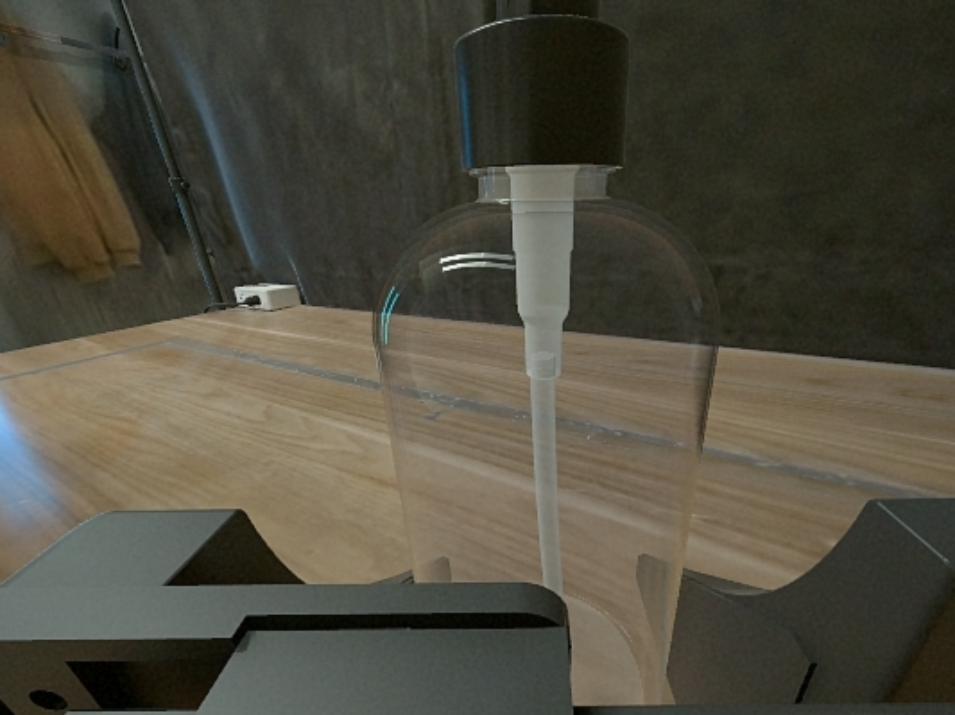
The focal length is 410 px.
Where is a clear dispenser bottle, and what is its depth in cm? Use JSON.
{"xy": [592, 452], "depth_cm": 6.0}
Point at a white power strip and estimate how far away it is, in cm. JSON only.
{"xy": [285, 296], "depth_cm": 89.9}
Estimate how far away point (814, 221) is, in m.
0.446
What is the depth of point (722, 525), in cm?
22.1
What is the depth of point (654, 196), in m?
0.510
